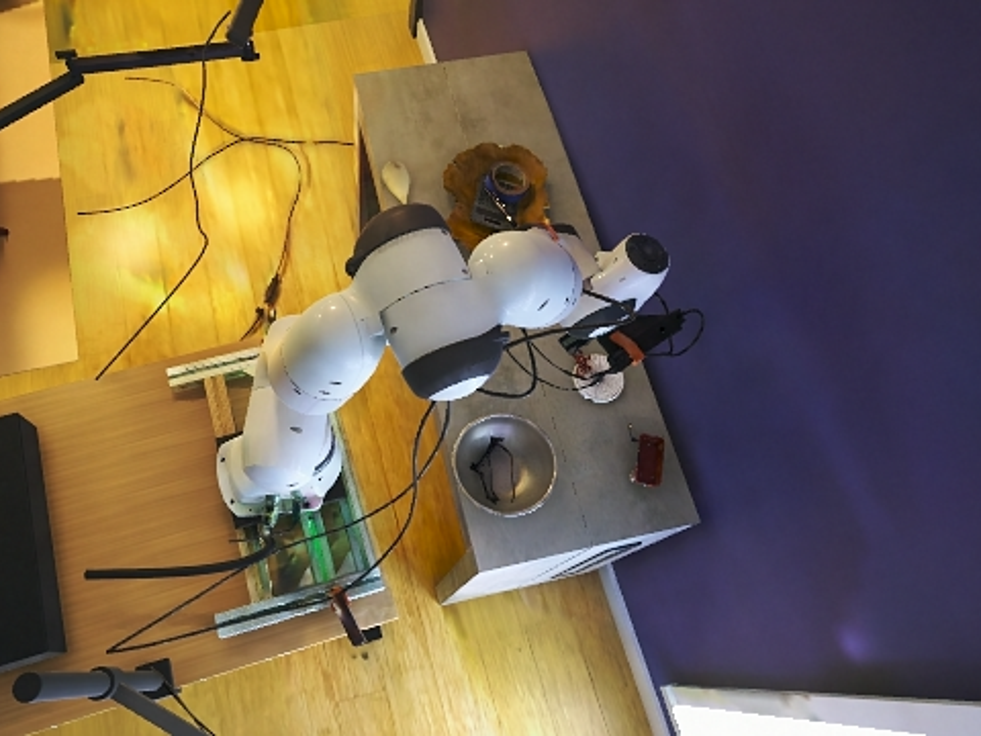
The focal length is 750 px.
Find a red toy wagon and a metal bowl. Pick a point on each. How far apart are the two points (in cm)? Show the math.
Red toy wagon: pixel (642, 473), depth ~ 144.6 cm
Metal bowl: pixel (532, 444), depth ~ 145.0 cm
Offset across the image ~ 21.9 cm
Depth offset = 145.0 - 144.6 = 0.4 cm
Straight-line distance = sqrt(offset across the image**2 + depth offset**2) = sqrt(21.9**2 + 0.4**2) = 21.9 cm
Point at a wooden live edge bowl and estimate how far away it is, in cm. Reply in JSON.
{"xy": [471, 168], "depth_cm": 168.2}
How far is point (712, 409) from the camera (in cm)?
137.3
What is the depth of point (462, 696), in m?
2.003
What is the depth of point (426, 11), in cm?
269.5
